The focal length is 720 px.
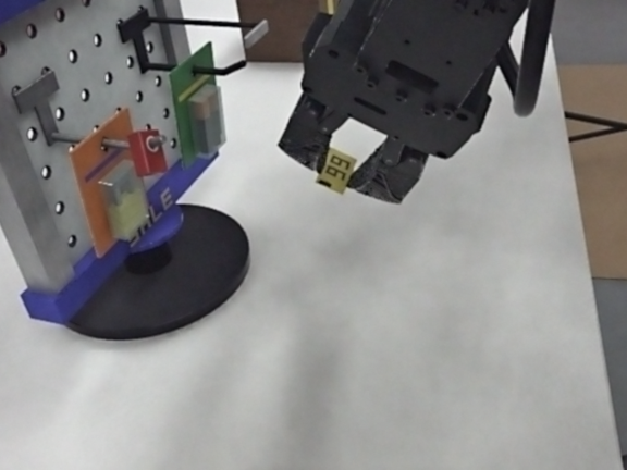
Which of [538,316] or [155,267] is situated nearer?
[538,316]

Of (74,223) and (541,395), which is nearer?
(541,395)

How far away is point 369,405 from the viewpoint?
416 millimetres

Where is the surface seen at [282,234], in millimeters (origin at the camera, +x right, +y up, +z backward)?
(-24, 0, -561)

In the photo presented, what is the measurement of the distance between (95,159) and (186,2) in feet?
2.363

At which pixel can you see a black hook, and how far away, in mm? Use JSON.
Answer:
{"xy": [130, 33], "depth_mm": 470}

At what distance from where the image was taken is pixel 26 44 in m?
0.393

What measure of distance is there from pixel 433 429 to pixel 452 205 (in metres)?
0.221

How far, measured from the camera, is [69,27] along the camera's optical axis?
421 millimetres

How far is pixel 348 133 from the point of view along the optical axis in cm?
68.3

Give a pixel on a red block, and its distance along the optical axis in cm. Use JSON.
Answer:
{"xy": [154, 164], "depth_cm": 39.2}

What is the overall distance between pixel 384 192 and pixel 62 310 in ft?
0.670

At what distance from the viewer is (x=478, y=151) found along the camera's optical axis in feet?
2.069

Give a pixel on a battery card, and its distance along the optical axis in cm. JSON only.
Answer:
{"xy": [198, 113], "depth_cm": 48.3}

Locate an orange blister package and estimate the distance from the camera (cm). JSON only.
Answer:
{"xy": [111, 221], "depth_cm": 42.4}

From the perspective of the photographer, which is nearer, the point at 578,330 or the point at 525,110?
the point at 525,110

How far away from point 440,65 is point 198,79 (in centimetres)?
27.2

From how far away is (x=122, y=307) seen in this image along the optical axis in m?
0.492

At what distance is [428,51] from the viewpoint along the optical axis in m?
0.244

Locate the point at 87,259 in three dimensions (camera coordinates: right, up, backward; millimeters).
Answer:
(-142, -15, -456)

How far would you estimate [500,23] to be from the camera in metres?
0.219

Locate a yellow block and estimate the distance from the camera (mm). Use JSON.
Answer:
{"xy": [344, 168], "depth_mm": 473}
